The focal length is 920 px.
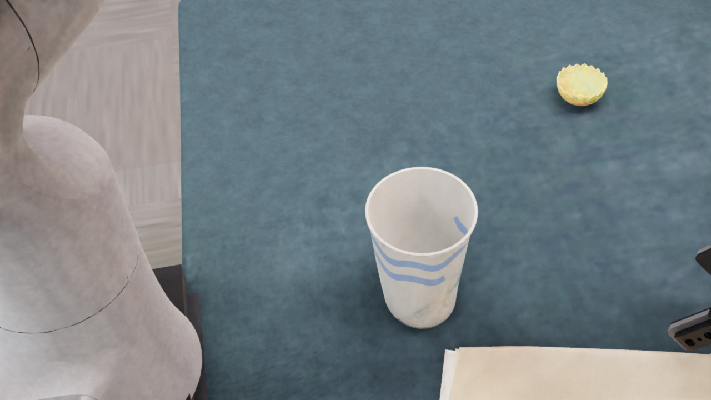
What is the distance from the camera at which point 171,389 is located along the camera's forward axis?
661 millimetres

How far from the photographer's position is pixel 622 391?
2.127 ft

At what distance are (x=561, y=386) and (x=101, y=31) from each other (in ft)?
5.80

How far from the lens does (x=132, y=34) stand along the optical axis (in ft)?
7.09

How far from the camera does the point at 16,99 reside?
17.13 inches

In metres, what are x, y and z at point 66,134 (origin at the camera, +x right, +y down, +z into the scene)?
(-0.167, -0.038, 0.536)

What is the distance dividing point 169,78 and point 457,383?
150.8 centimetres

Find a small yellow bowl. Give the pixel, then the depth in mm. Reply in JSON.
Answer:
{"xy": [579, 88], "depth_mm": 895}

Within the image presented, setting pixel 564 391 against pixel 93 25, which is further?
pixel 93 25

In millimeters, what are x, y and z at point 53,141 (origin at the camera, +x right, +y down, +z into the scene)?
(-171, -33, 524)

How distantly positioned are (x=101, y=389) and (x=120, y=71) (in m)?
1.58

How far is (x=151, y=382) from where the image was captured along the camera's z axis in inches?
25.15

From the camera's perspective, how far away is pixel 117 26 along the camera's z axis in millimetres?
2183

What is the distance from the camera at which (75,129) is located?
54.8cm

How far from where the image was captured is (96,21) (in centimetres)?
219.9

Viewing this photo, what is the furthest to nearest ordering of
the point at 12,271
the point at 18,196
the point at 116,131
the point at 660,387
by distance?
the point at 116,131, the point at 660,387, the point at 12,271, the point at 18,196

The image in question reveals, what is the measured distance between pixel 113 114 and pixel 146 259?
1.44 meters

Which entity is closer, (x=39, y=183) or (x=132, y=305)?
(x=39, y=183)
